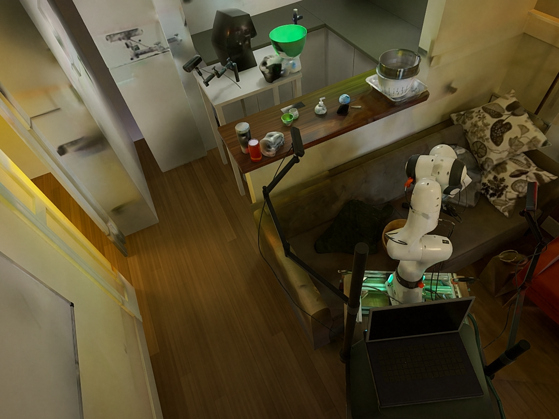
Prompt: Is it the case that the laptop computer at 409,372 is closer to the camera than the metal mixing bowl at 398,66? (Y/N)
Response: Y

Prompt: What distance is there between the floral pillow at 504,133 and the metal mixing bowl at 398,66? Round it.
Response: About 0.8 m

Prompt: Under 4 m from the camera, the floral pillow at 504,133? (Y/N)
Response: Y

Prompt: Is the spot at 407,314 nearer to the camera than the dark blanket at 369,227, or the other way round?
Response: The spot at 407,314

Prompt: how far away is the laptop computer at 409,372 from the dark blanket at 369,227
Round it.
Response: About 1.2 m

